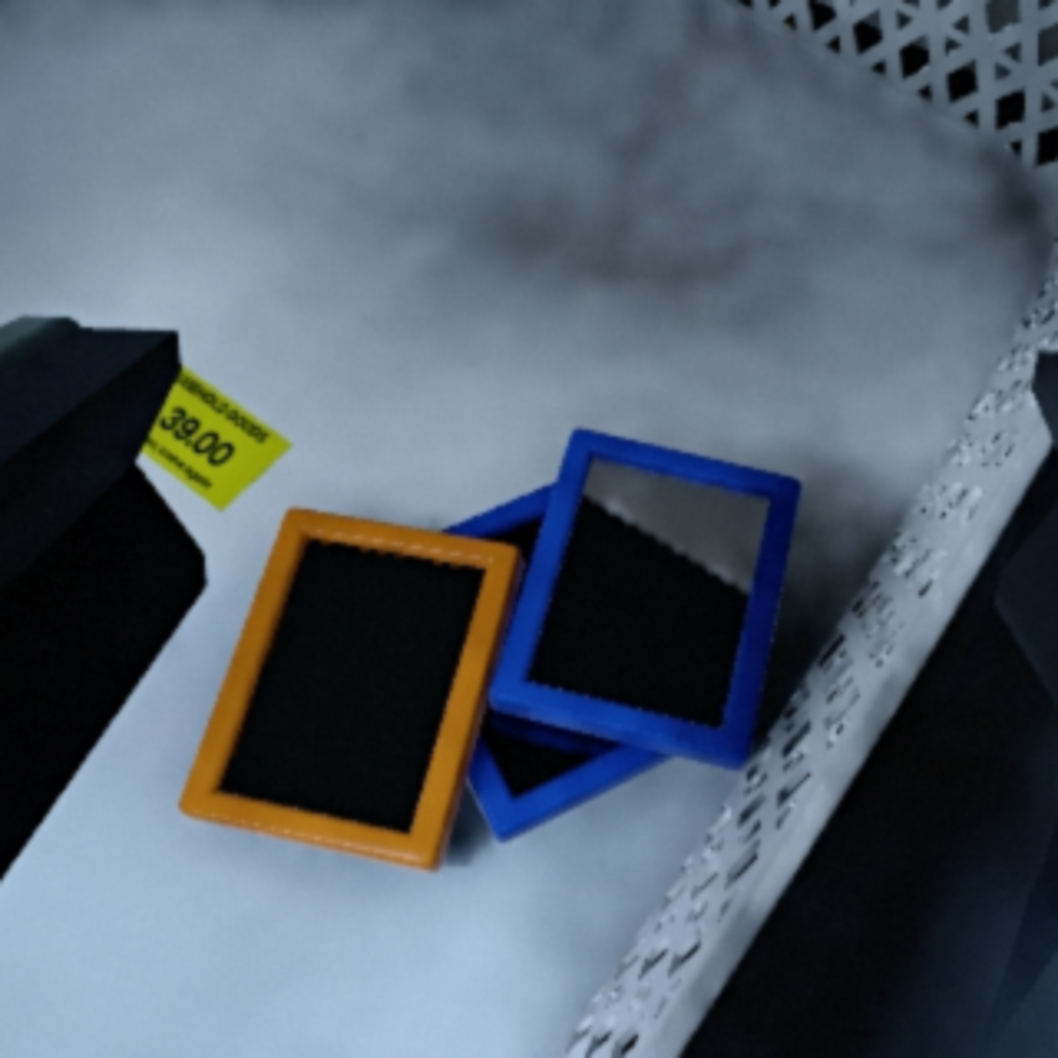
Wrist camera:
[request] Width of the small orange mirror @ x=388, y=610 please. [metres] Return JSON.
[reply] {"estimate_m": 0.042}
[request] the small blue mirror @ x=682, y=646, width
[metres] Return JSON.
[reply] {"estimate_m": 0.041}
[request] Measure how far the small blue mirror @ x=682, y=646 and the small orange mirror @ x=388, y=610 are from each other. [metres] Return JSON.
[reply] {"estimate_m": 0.048}
